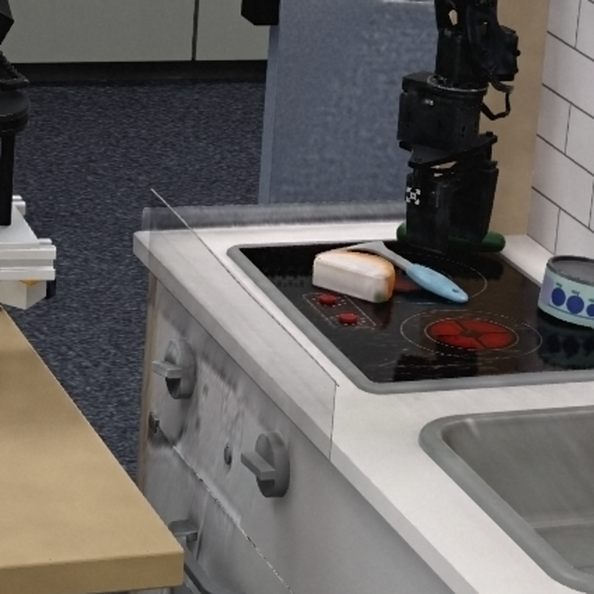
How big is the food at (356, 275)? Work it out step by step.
Physical size ≈ 5.7 cm
Endpoints: (313, 268), (393, 282)
Size in pixels = sqrt((393 - 313)^2 + (282 - 268)^2) = 81 px
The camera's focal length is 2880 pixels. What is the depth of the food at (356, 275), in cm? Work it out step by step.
Depth = focal length * physical size / size in pixels = 2880 * 5.7 / 81 = 202.7 cm
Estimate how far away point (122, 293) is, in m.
3.505
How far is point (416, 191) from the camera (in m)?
1.863
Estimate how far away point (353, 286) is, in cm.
190.5
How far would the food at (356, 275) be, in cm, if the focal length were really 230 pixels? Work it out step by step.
Depth = focal length * physical size / size in pixels = 230 * 5.7 / 81 = 16.2 cm
